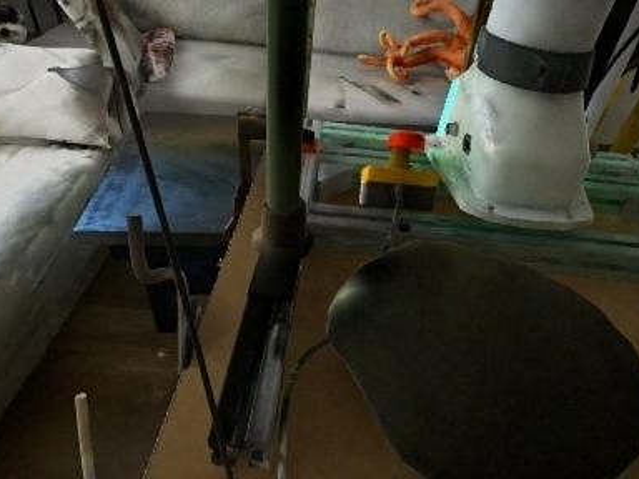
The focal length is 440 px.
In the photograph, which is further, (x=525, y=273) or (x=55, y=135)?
(x=55, y=135)

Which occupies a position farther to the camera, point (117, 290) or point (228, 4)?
point (228, 4)

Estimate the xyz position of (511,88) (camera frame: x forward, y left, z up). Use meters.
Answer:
(0.437, -0.193, 0.151)

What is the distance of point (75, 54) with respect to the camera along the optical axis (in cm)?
144.3

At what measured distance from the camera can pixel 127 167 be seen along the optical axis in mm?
1155

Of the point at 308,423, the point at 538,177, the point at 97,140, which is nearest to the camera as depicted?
the point at 308,423

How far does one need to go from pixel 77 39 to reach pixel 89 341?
1.307 meters

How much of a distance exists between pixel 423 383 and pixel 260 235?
0.687 ft

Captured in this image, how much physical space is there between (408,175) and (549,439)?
288 millimetres

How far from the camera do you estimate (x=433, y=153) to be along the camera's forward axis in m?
0.518

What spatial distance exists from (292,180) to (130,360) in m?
1.041

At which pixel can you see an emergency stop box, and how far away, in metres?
[423, 188], 0.469 metres

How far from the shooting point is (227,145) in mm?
1282

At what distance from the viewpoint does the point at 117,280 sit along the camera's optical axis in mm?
1427

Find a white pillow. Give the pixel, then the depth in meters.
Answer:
[19,77], 1.340 meters

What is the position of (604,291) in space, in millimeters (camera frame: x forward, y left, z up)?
(452, -298, -55)

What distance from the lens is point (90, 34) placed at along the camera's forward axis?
1373 mm

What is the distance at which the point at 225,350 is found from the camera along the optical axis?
369mm

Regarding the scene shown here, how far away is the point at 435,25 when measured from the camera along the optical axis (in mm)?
1872
